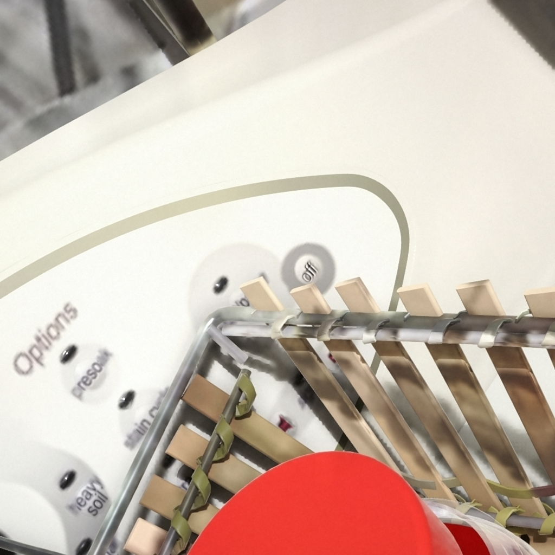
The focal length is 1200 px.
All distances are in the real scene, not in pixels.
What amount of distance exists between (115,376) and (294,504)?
5.39 inches

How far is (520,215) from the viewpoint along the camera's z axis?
41.4cm

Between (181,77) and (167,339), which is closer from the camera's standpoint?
(167,339)

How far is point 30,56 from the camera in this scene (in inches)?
28.81

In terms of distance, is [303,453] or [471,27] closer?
[303,453]

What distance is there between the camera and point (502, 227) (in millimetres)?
411

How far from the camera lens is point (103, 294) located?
1.206 feet

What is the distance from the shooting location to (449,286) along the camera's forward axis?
1.322 ft

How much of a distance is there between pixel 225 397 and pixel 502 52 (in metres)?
0.161

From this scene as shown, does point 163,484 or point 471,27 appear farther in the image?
point 471,27

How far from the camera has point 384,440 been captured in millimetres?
392

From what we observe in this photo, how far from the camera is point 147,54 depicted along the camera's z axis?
0.789 m

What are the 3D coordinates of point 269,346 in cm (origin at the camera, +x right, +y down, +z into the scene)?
(-0.3, 2.2, 38.1)

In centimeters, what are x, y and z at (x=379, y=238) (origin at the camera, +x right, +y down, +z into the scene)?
(3.4, -1.3, 39.6)

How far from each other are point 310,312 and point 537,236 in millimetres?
121

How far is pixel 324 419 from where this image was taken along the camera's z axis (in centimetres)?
38.6

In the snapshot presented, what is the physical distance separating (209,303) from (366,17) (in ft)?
0.413
